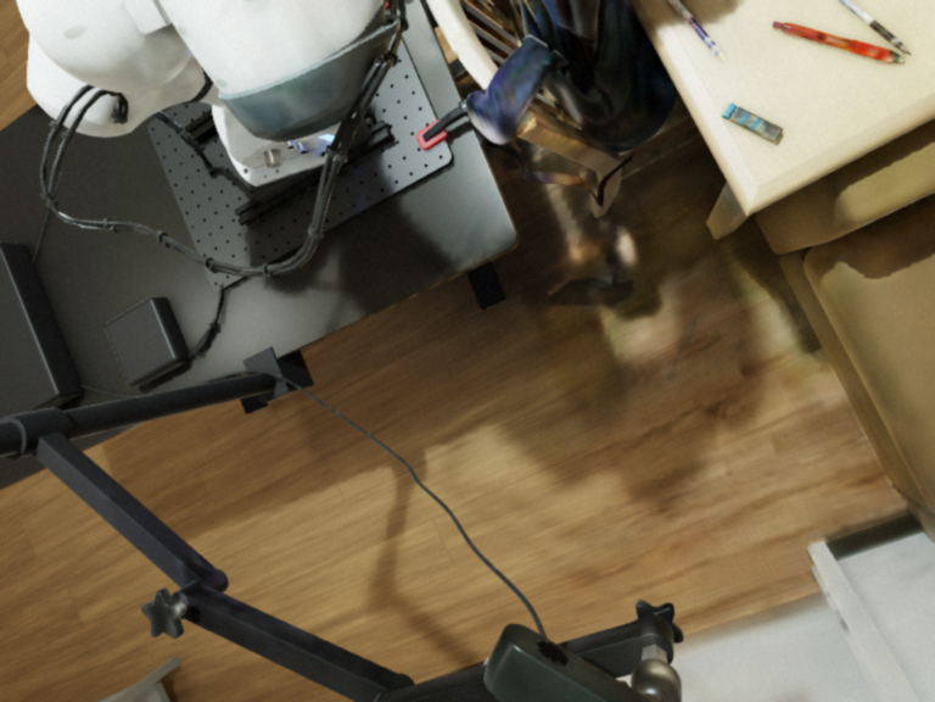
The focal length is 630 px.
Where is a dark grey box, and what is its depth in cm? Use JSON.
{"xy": [146, 351], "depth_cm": 105.8}
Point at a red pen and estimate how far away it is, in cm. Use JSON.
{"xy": [882, 54], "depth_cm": 74.2}
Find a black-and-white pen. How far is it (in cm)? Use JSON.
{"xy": [869, 23], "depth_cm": 74.8}
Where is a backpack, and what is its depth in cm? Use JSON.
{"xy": [589, 56], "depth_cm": 80.4}
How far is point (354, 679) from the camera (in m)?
0.516
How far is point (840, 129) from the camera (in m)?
0.771
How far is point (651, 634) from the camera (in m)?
0.410
